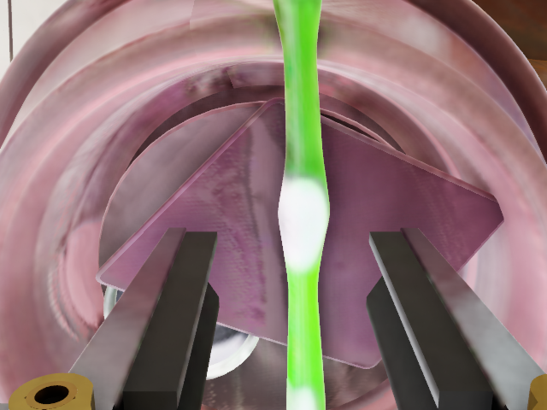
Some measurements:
(1) What is the distance between the camera and the green toothbrush near (x=302, y=358)? I need it in cm.
Solution: 18 cm
(2) closer to camera: the surface at (x=449, y=269) or the surface at (x=195, y=3)?
Solution: The surface at (x=449, y=269)
(3) I'm wondering how far the surface at (x=426, y=291) is from the green toothbrush near (x=302, y=358). I need it in cm.
Solution: 7 cm
